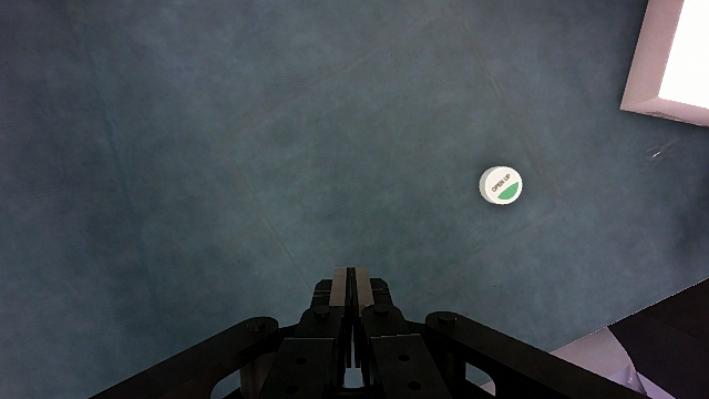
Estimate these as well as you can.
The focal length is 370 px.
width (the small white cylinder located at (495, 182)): 3.2 cm
